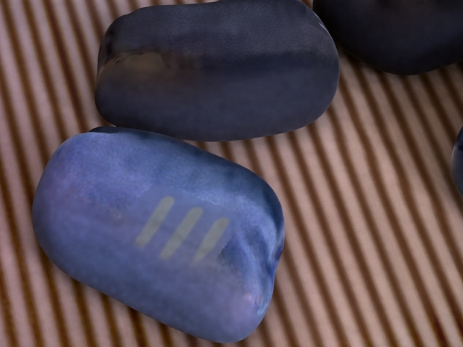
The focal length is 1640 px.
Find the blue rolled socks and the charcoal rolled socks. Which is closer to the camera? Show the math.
Blue rolled socks: at (163, 212), depth ≈ 52.5 cm
Charcoal rolled socks: at (152, 73), depth ≈ 57.8 cm
Comparison: 52.5 < 57.8
Closer: blue rolled socks
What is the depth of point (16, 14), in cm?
64.2
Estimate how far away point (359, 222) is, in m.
0.578
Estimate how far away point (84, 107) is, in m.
0.611
